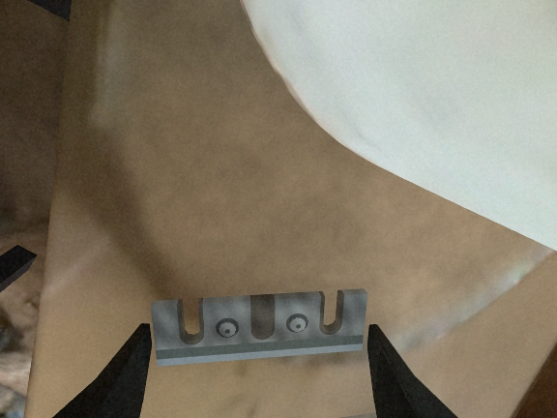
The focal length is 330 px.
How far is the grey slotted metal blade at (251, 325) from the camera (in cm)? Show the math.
Actual size ≈ 8.5 cm
Opposite edges: (153, 333), (365, 317)
Apparent size = √((365 − 153)² + (333 − 317)²) = 213 px
Distance = focal length × actual size ÷ apparent size = 330 × 8.5 ÷ 213 = 13.2 cm
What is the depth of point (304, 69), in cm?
7.3
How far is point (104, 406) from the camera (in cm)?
9.8
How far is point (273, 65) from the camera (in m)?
0.102
